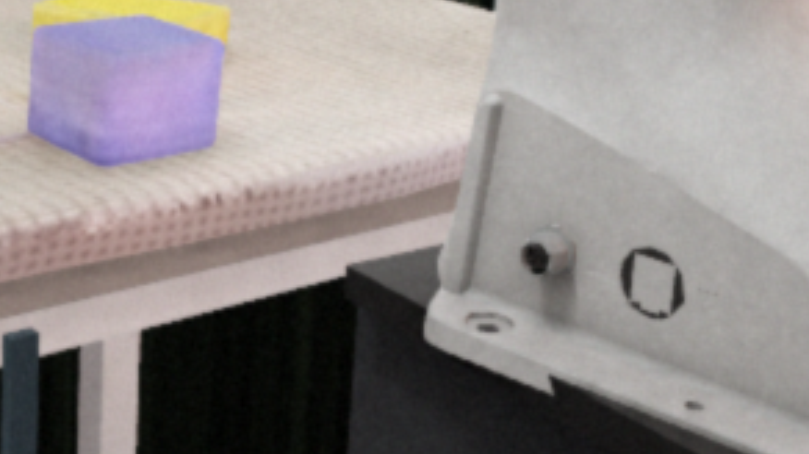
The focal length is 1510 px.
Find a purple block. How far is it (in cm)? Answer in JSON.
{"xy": [98, 117], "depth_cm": 69.5}
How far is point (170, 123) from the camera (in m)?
0.717
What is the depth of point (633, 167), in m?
0.479
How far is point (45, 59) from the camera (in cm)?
72.6
